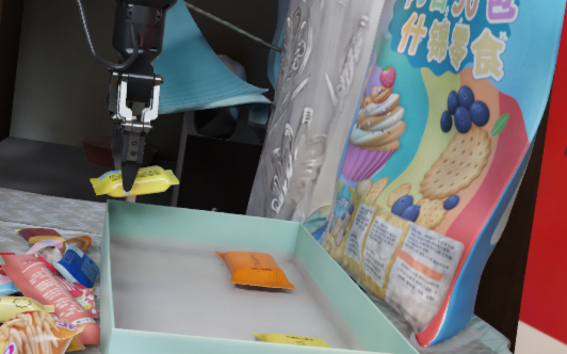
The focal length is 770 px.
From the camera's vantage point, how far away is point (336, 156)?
116.6cm

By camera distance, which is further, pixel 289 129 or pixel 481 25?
pixel 289 129

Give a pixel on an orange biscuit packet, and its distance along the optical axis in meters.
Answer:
(243, 261), 0.800 meters

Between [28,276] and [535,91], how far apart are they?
472 millimetres

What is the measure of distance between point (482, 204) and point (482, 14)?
0.613ft

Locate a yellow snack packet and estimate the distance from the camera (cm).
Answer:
(152,179), 75.2 cm

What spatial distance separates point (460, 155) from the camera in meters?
0.79

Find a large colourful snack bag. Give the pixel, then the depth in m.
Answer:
[471, 153], 0.776 m

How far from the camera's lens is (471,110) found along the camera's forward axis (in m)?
0.78

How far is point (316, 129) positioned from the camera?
115.9 centimetres

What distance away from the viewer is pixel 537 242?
2.194 feet

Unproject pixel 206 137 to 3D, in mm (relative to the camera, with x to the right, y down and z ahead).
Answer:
(-207, -107, 2044)

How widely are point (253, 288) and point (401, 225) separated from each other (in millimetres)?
166

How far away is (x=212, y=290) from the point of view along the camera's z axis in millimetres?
751

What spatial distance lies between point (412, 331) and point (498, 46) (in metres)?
0.28

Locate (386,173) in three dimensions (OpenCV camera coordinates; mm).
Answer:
(117, -4, 881)

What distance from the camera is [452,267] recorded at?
0.73m

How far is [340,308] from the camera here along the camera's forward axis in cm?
71.6

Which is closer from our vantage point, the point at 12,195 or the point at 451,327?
the point at 451,327

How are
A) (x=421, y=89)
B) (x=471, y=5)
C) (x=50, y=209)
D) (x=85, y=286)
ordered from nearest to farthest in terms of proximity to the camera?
(x=85, y=286), (x=471, y=5), (x=421, y=89), (x=50, y=209)
